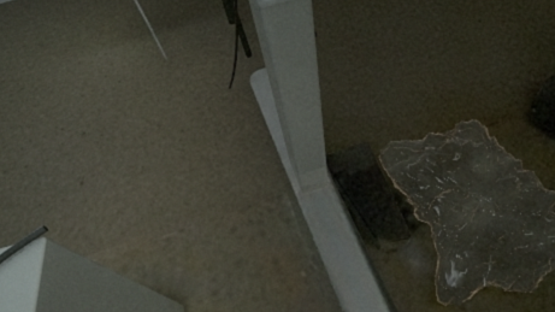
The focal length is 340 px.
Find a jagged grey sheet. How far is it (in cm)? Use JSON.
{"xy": [514, 229], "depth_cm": 47.9}
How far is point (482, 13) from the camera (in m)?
0.849
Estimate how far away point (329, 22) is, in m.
0.902
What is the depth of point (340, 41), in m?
0.855
